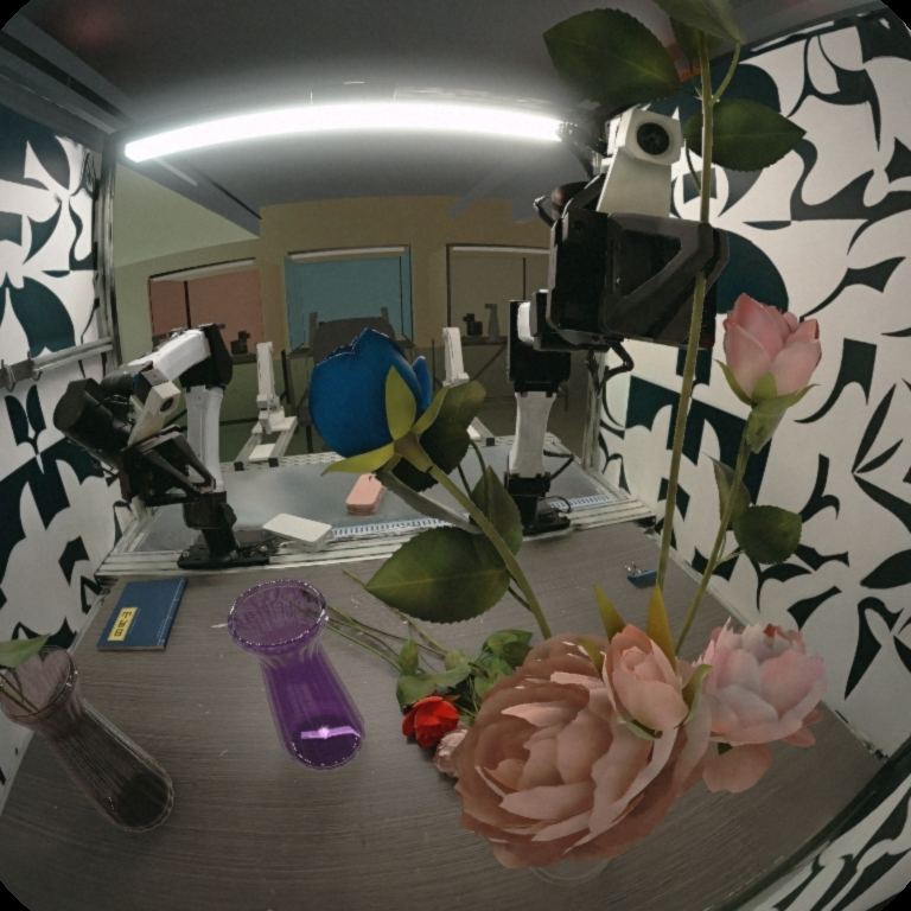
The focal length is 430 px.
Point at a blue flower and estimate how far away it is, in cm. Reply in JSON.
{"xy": [367, 418], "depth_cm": 16.5}
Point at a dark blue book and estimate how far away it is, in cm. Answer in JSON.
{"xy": [153, 609], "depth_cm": 58.6}
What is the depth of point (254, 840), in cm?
27.9
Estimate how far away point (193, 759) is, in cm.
35.6
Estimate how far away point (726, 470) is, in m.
0.255
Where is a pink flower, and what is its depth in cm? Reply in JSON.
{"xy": [782, 361], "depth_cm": 16.5}
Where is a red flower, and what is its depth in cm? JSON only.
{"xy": [434, 725], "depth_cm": 41.2}
